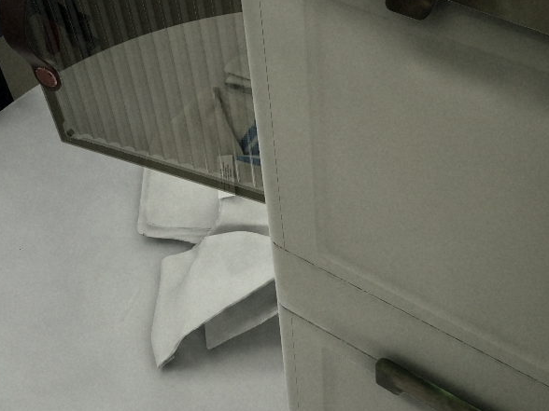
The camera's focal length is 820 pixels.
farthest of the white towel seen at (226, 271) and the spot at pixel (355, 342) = The white towel seen at (226, 271)
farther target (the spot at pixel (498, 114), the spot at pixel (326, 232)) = The spot at pixel (326, 232)
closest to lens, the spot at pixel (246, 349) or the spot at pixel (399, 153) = The spot at pixel (399, 153)
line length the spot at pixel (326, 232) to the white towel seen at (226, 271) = 37 cm
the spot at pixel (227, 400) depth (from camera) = 78 cm
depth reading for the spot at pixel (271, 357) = 81 cm
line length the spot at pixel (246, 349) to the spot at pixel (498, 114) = 55 cm
